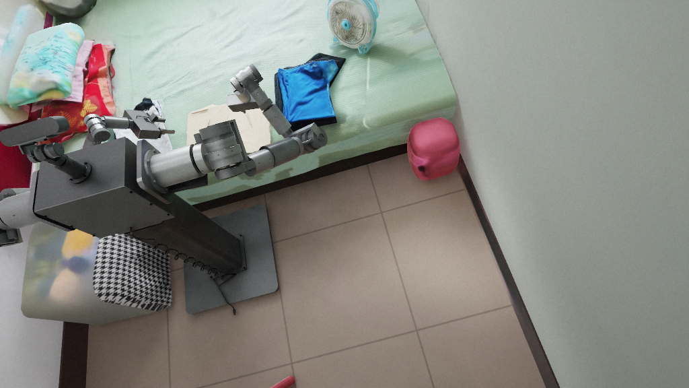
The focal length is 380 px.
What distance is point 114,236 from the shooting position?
171.3 cm

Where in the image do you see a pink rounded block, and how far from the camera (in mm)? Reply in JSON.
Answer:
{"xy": [426, 141], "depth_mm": 1696}

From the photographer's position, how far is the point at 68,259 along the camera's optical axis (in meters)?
1.616

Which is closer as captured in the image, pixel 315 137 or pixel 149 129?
pixel 315 137

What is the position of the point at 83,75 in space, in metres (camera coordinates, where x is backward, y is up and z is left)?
(-1.910, 0.594, 1.305)

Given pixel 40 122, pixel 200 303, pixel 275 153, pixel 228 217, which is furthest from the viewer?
pixel 228 217

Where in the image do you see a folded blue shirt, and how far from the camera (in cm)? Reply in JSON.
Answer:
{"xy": [297, 96], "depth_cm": 171.0}

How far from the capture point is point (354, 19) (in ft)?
5.617

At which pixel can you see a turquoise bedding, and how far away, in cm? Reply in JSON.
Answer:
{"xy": [44, 79], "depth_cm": 172.8}

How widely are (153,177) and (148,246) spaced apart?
0.915 metres

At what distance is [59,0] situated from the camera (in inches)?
84.44

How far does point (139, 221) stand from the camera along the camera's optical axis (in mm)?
1259

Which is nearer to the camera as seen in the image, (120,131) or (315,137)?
(315,137)

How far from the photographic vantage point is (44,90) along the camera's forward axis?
5.721 feet

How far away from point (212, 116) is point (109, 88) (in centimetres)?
62.8

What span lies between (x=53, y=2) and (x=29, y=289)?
63.85 inches

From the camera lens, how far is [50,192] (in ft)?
3.566

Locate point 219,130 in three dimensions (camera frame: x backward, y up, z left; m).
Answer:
(-1.115, 0.186, 0.365)

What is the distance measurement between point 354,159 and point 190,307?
112.3cm

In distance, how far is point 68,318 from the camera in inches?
68.47
